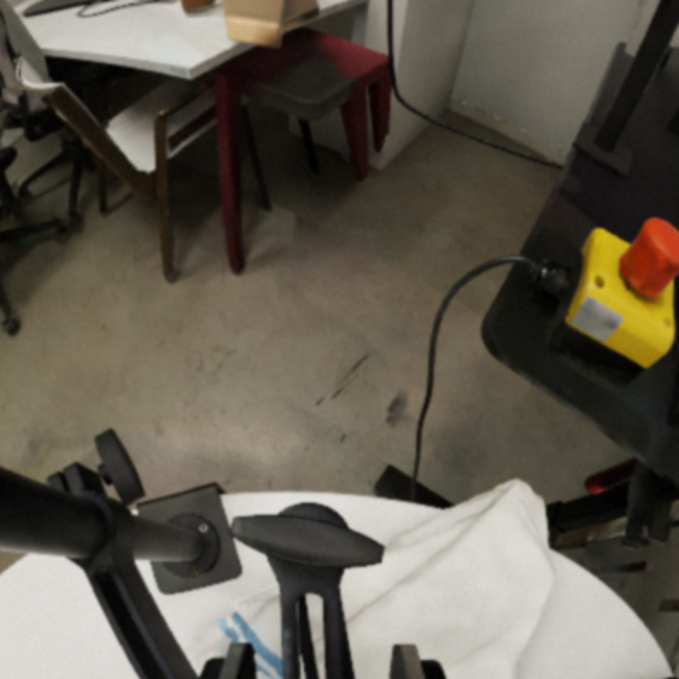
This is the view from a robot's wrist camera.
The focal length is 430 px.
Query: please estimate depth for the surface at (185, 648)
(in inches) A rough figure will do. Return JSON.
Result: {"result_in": 11}
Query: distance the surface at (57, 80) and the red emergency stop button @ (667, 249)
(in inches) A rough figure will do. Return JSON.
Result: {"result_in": 72}
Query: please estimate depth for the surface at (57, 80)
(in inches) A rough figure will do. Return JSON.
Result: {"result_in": 45}
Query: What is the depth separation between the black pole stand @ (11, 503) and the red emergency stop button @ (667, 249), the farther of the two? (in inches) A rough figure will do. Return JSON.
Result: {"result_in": 4}
